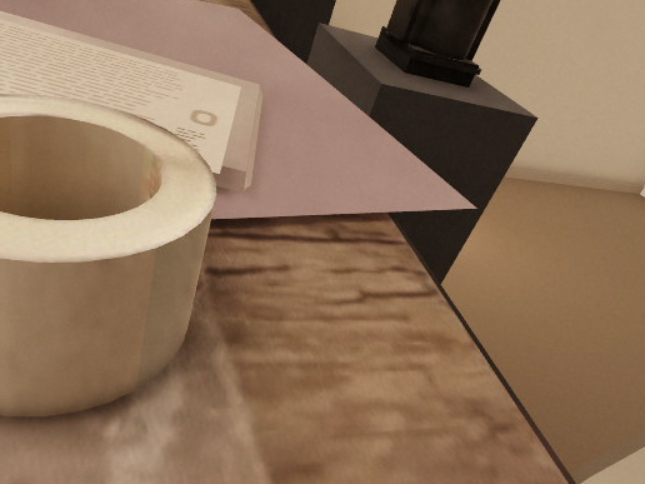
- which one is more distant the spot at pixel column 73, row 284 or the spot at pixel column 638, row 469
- The spot at pixel column 638, row 469
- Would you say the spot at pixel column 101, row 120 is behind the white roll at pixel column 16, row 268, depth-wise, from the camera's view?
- Yes
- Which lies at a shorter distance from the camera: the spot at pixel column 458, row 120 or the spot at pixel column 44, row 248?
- The spot at pixel column 44, row 248
